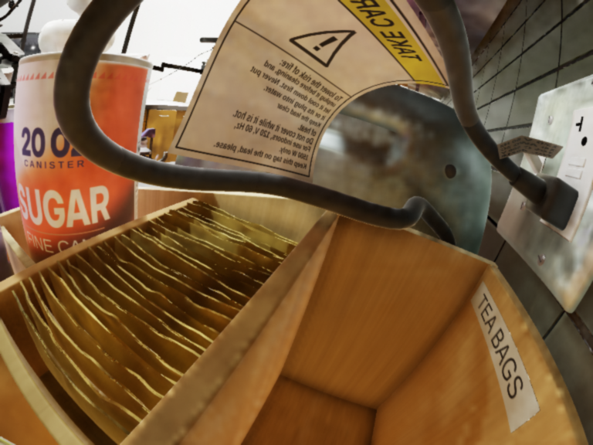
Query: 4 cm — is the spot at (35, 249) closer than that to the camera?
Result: no
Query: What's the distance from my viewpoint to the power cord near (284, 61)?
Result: 7.5 cm
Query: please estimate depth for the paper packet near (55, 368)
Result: 3.9 cm
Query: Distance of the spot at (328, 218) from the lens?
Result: 10.4 cm
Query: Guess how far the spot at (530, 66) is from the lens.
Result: 14.7 cm
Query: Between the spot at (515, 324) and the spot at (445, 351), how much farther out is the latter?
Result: 4.2 cm
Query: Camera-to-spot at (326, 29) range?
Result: 6.4 cm
